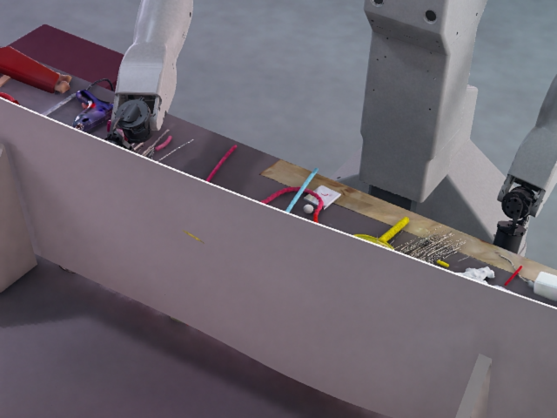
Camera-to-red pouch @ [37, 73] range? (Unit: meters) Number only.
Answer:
3.03
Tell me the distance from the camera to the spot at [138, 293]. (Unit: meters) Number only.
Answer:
2.43
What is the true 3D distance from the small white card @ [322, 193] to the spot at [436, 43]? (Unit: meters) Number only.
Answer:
0.40
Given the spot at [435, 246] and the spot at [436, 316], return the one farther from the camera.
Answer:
spot at [435, 246]
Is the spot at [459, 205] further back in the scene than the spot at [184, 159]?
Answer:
Yes.
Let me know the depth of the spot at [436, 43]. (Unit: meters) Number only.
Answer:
2.84
